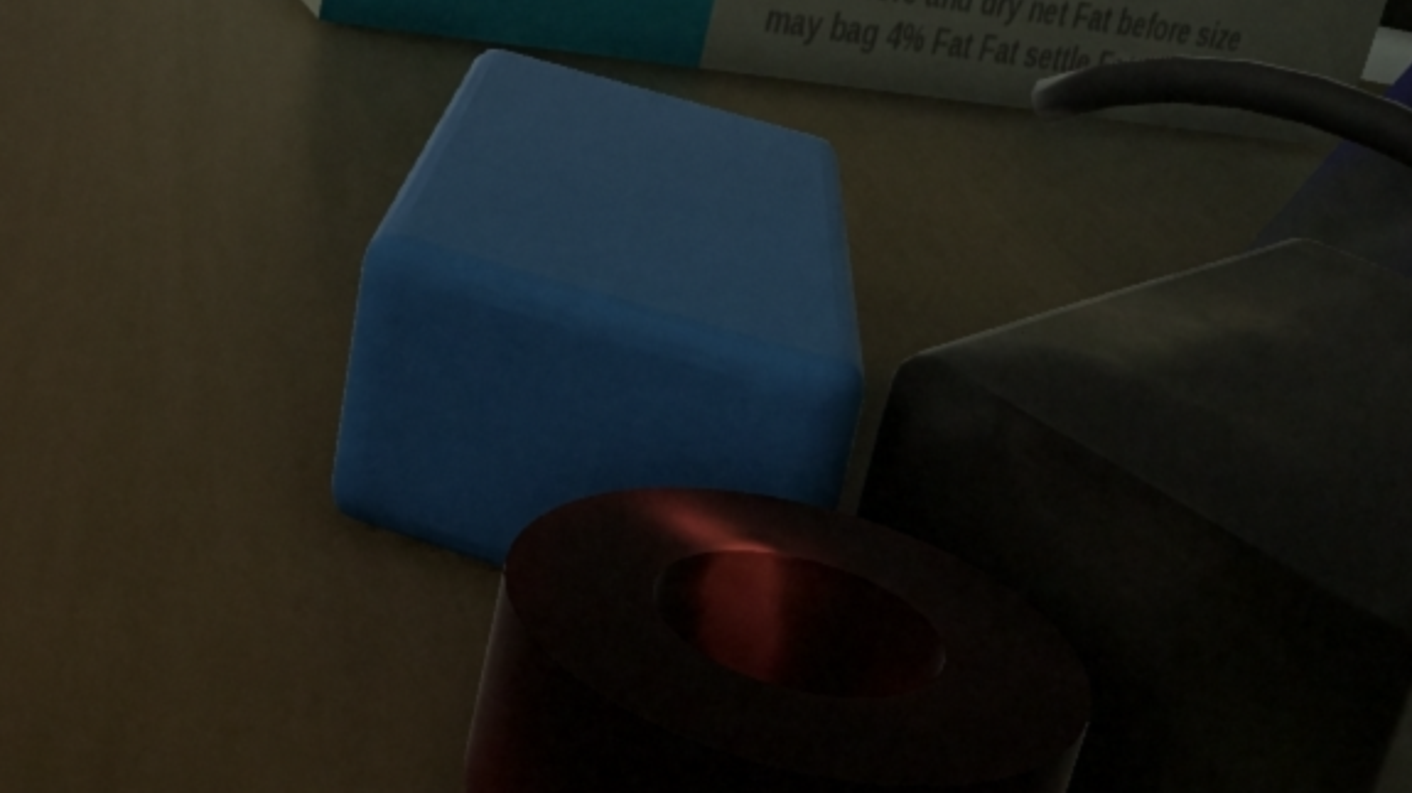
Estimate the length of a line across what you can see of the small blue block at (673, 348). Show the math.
Actual size ~ 4.9 cm
Edge pixels: (361, 276), (864, 392)
Size in pixels = sqrt((864 - 361)**2 + (392 - 276)**2) = 516 px
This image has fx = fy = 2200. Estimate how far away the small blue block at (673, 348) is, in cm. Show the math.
Depth = focal length * actual size / size in pixels = 2200 * 4.9 / 516 = 20.9 cm
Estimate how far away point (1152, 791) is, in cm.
18.5
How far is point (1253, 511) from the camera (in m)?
0.187
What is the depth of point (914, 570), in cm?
19.0
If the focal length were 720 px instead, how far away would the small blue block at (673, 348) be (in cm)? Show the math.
Depth = focal length * actual size / size in pixels = 720 * 4.9 / 516 = 6.8 cm
